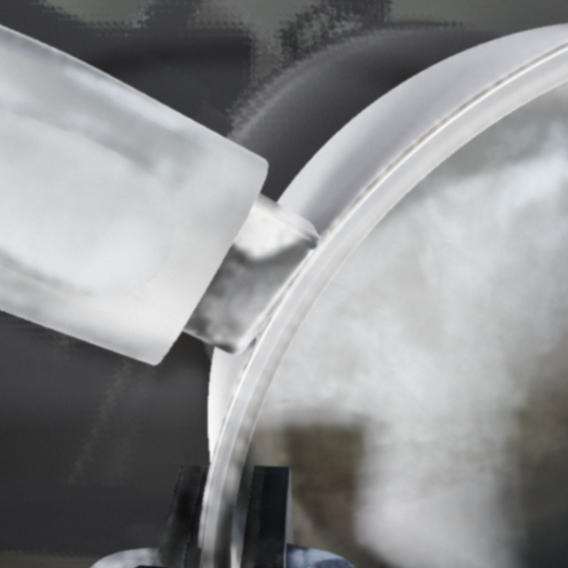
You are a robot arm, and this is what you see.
I want to know how far pixel 221,464 is from the camera. Measure in mm. Tell me briefly. -> The camera sees pixel 221,464 at a depth of 139 mm.
Based on this photo, what's the distance between pixel 427,526 and pixel 31,69, in mm? Tell me briefly. -> The segment joining pixel 427,526 and pixel 31,69 has a length of 176 mm.
camera to pixel 200,222 distance pls
Measure in mm. Tell me briefly. -> Measured from the camera, pixel 200,222 is 133 mm away.
If you measured straight from pixel 280,169 to pixel 344,488 with a ruler, what would you get, in mm? Tell me briefly. -> Pixel 280,169 and pixel 344,488 are 93 mm apart.
Give the depth of pixel 280,169 relative to the camera. Measure in mm. Tell me briefly. -> The distance from the camera to pixel 280,169 is 255 mm.
